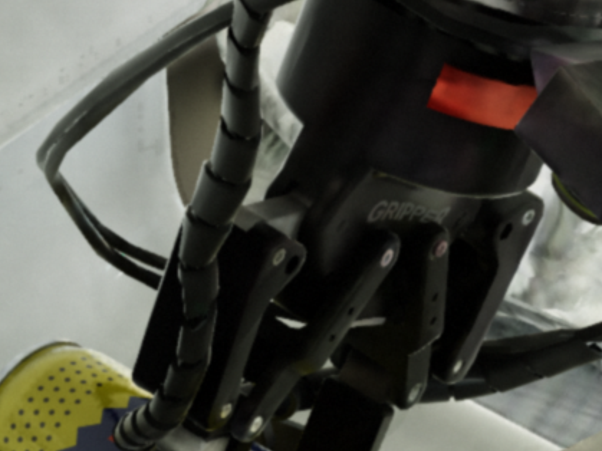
how far away is the spot at (12, 147) from the camera in this shot
=> Roughly 193 cm from the viewpoint.
How much distance lies between the spot at (12, 147) and the spot at (190, 359), point to point?
=> Close to 26 cm.
Please tell me the depth of the spot at (161, 336) as seen from the camera.
=> Maybe 170 cm.
Report the depth value at the spot at (190, 359).
=> I'd say 168 cm.
Estimate depth: the spot at (487, 322).
=> I'd say 180 cm.
